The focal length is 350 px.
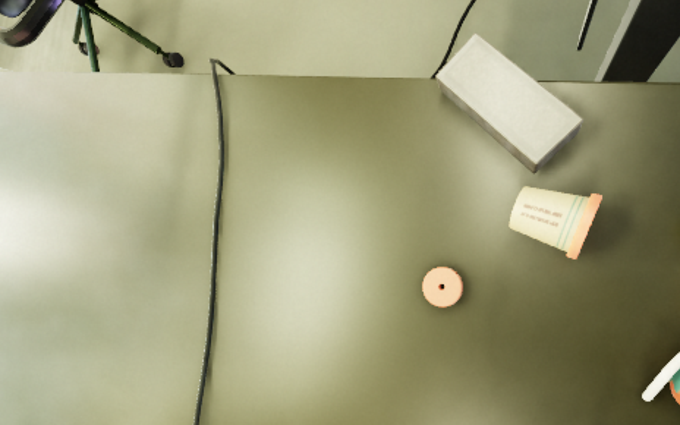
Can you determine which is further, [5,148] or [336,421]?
[5,148]

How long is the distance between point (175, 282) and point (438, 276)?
340mm

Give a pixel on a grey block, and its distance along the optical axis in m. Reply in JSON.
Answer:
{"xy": [490, 74], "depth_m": 0.300}

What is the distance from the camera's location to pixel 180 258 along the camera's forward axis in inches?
18.64

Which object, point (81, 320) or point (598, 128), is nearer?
point (598, 128)

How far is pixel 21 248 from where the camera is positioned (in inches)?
24.76

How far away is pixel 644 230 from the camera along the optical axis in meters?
0.248

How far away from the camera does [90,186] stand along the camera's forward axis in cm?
57.3

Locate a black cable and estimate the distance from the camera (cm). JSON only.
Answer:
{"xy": [205, 358], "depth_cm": 42.3}

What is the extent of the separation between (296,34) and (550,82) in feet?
4.156

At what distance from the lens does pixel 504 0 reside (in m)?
1.065

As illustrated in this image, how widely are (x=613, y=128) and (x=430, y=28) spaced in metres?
1.031

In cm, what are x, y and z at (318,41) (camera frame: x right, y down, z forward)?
(-5.1, -60.0, 135.7)

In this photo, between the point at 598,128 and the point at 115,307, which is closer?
the point at 598,128

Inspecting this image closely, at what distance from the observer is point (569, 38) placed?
3.148 feet

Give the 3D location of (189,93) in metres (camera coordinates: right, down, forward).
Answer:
(-0.184, -0.149, 0.508)

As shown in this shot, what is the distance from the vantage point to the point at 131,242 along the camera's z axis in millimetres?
519

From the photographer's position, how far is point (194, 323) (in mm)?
448

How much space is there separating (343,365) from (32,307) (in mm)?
524
